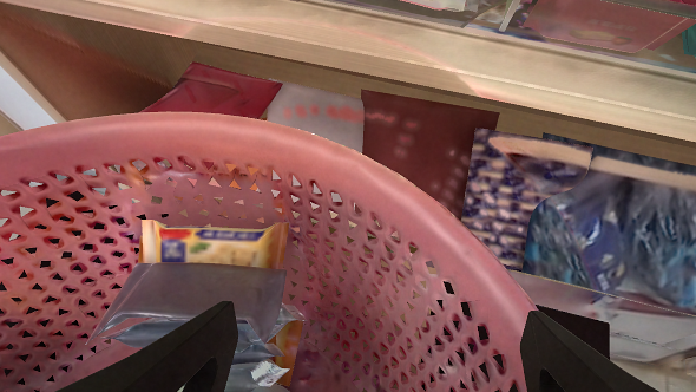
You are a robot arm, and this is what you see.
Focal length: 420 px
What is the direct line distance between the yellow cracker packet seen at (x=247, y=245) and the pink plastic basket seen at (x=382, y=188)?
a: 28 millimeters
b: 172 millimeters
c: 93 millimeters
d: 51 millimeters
c
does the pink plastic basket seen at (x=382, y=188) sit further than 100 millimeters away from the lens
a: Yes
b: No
a
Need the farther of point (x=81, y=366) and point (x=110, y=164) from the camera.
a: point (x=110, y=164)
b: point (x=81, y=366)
b
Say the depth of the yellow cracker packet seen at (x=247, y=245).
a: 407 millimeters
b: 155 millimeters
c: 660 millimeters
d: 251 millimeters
d
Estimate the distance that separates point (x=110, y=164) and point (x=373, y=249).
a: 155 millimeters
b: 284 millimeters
a
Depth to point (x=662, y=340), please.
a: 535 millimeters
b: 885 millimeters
a
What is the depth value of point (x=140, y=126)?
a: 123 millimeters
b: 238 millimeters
b
